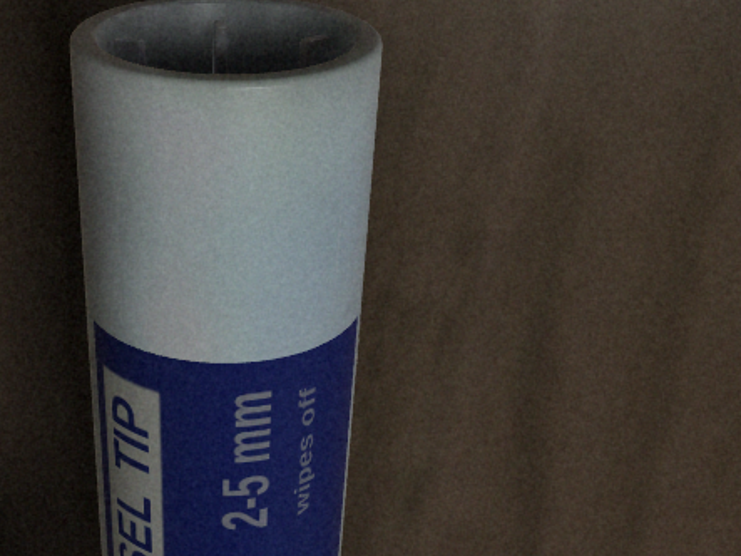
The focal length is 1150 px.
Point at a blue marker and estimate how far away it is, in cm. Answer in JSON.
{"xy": [228, 221], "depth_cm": 6.1}
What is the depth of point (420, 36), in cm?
10.1
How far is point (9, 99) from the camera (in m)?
0.105
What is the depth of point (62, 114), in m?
0.106
